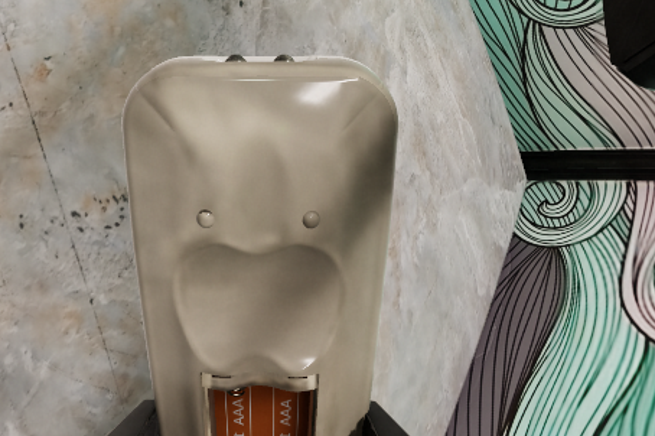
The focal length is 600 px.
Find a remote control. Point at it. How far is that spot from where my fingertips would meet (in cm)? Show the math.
Where the fingertips would meet: pixel (260, 424), depth ≈ 13.9 cm
Remote control: pixel (280, 207), depth ≈ 10.0 cm
Ahead = object depth - fingertip depth = 10.0 - 13.9 = -3.9 cm
Right of the fingertips ≈ 0.4 cm
Down from the fingertips ≈ -4.8 cm
Distance = sqrt(ahead^2 + right^2 + down^2) = sqrt((-3.9)^2 + 0.4^2 + (-4.8)^2) = 6.2 cm
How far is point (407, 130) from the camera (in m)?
0.47
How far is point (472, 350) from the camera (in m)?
0.60
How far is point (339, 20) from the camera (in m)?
0.39
